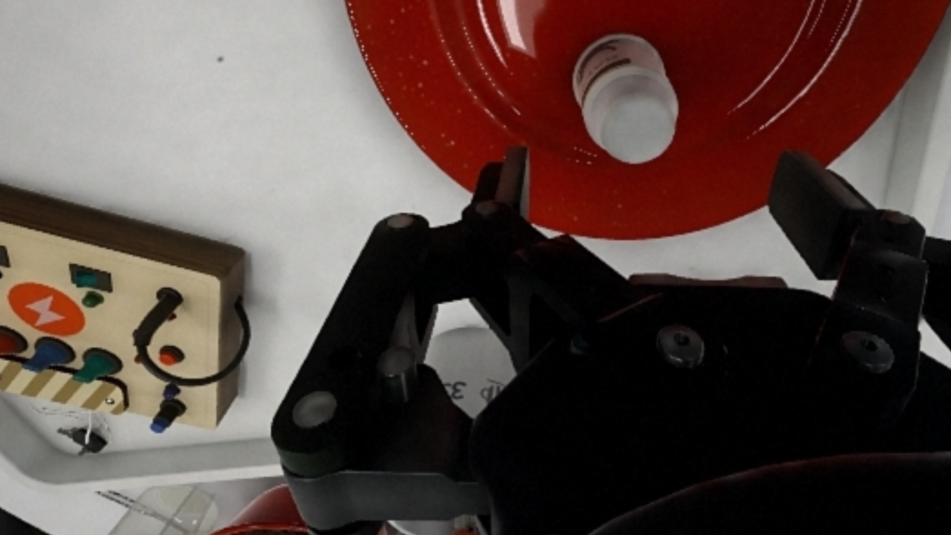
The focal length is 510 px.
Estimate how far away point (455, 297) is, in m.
0.12
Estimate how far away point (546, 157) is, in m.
0.26
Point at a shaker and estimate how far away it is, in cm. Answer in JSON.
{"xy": [640, 100], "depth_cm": 18.8}
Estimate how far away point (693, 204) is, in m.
0.27
